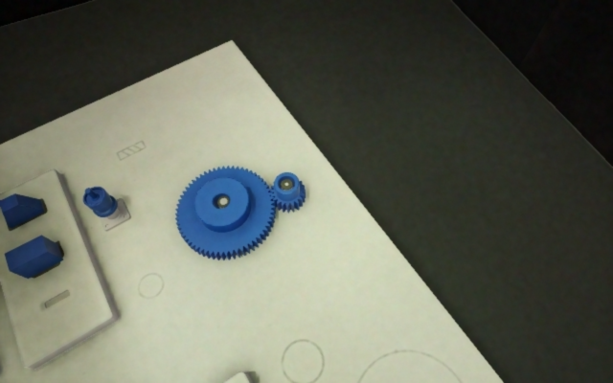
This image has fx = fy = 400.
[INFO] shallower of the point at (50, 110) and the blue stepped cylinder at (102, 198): the blue stepped cylinder at (102, 198)
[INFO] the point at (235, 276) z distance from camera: 242 mm
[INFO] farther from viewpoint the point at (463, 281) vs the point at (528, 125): the point at (528, 125)
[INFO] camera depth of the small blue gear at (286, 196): 247 mm
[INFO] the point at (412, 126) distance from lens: 298 mm
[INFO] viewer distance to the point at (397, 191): 274 mm
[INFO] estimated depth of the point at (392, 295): 234 mm
